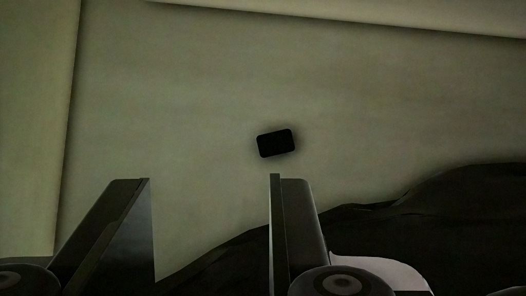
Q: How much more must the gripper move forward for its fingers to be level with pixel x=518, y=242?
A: Looks like 3.0 cm.
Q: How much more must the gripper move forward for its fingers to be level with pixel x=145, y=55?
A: Looks like 9.9 cm.
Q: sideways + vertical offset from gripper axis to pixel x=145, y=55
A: It's 3.0 cm left and 2.3 cm up.
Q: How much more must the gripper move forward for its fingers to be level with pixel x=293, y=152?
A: Looks like 8.4 cm.
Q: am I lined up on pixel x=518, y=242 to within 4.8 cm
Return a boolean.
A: false
